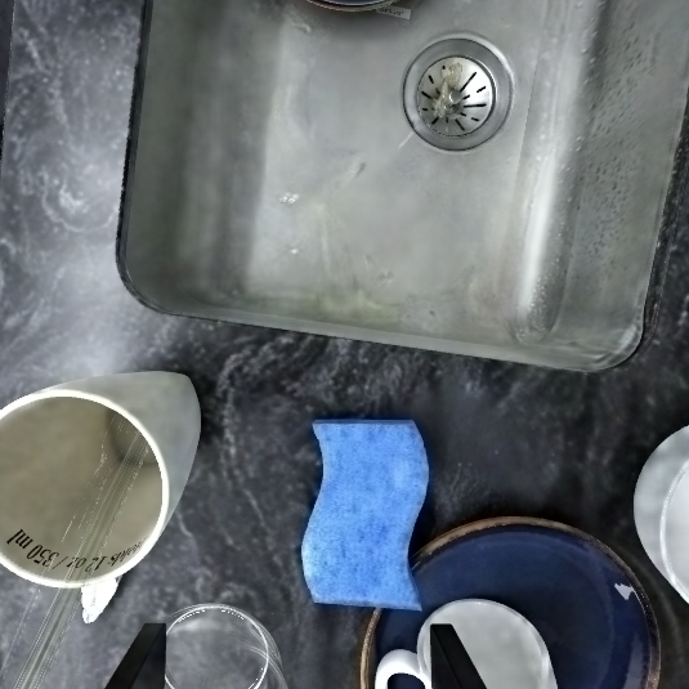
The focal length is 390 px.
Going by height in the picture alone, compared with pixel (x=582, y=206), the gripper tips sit lower.
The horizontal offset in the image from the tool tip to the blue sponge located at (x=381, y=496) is 5.1 cm right.
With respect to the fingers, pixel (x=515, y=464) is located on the right.
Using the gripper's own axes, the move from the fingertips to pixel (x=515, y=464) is 15.9 cm right, 1.9 cm up and 15.2 cm forward.
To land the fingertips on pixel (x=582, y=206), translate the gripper 27.0 cm right, 24.6 cm up and 21.5 cm forward.
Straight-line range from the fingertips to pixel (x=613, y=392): 28.2 cm.
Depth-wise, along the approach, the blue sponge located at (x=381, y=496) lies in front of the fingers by 11.3 cm.
